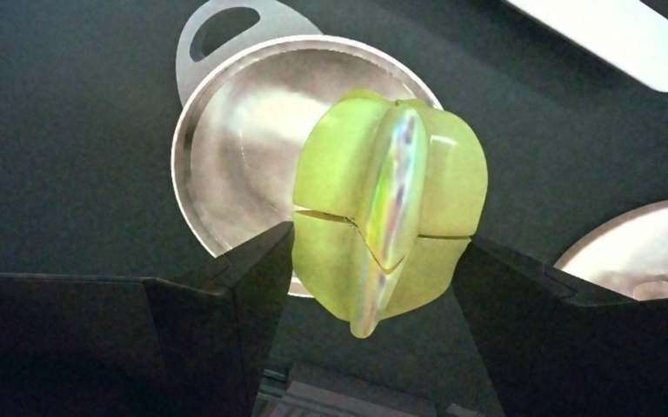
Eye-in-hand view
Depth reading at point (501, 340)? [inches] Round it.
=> about 3 in
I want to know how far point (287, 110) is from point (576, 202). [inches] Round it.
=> about 7 in
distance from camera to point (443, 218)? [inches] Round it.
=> about 3 in
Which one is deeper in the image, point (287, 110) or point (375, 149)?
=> point (287, 110)
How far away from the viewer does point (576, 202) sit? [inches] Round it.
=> about 8 in
